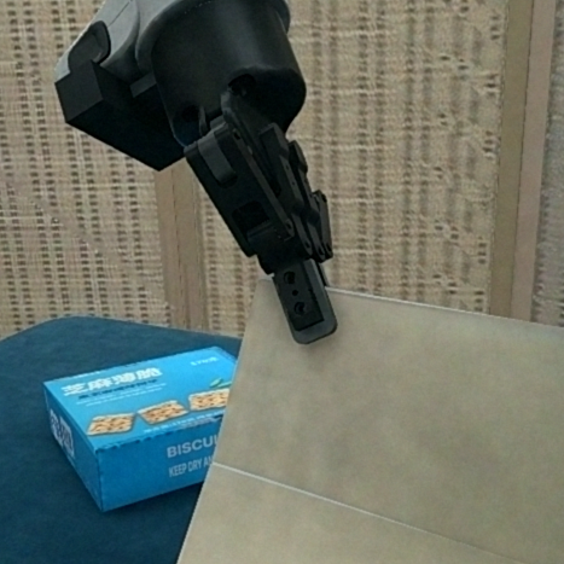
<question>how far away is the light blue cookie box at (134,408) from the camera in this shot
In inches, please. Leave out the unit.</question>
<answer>22.4</answer>
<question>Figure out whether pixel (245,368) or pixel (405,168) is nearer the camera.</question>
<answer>pixel (245,368)</answer>
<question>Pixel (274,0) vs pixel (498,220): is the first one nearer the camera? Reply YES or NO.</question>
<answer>YES</answer>
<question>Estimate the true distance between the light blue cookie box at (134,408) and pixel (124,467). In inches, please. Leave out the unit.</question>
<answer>2.3</answer>
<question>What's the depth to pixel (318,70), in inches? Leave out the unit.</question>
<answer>42.5</answer>
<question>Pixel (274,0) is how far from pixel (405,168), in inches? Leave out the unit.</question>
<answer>28.6</answer>
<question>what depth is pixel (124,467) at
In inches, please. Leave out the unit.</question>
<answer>20.5</answer>
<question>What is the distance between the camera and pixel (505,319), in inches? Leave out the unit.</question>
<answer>13.0</answer>
